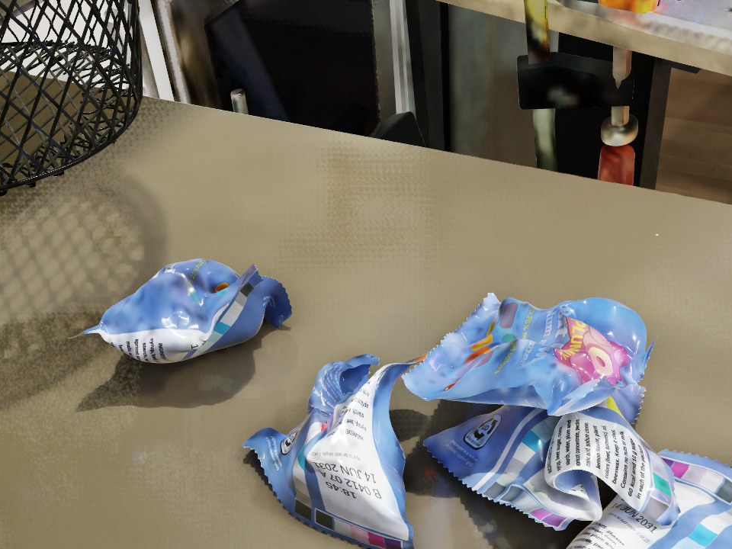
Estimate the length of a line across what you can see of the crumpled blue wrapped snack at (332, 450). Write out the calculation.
Real span ≈ 5.4 cm
Edges: (324, 531), (341, 362)
Span in pixels = √((341 − 324)² + (531 − 362)²) = 170 px
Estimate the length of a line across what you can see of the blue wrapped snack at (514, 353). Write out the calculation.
Real span ≈ 6.3 cm
Edges: (434, 350), (648, 359)
Span in pixels = √((648 − 434)² + (359 − 350)²) = 214 px
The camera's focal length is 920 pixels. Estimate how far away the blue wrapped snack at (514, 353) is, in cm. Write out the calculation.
Distance = focal length × real span ÷ span in pixels = 920 × 6.3 ÷ 214 = 27.1 cm
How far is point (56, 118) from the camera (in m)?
0.30
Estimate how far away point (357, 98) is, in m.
1.35
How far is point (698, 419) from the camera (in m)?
0.29
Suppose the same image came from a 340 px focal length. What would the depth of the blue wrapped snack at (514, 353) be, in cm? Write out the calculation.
Distance = focal length × real span ÷ span in pixels = 340 × 6.3 ÷ 214 = 10.0 cm
